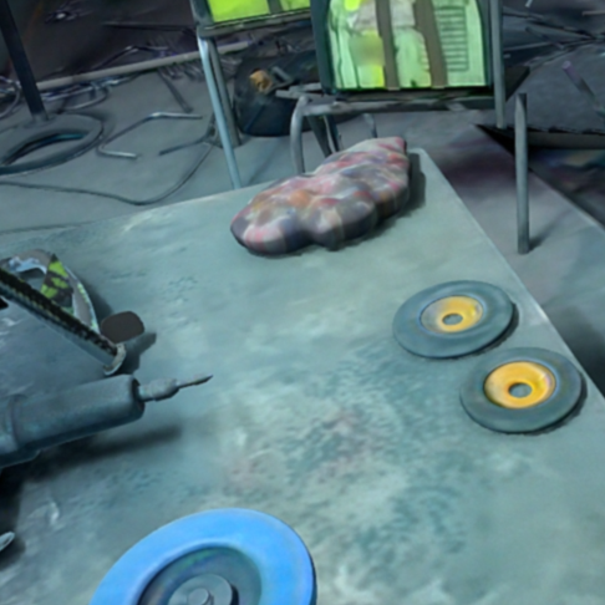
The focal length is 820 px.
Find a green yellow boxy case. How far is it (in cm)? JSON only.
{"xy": [391, 31], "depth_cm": 131.8}
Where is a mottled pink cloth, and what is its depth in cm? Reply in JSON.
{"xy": [379, 172], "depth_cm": 81.2}
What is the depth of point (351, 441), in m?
0.557
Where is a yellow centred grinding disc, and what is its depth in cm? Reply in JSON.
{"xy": [494, 405], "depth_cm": 54.7}
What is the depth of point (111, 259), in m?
0.827
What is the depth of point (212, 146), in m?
2.040
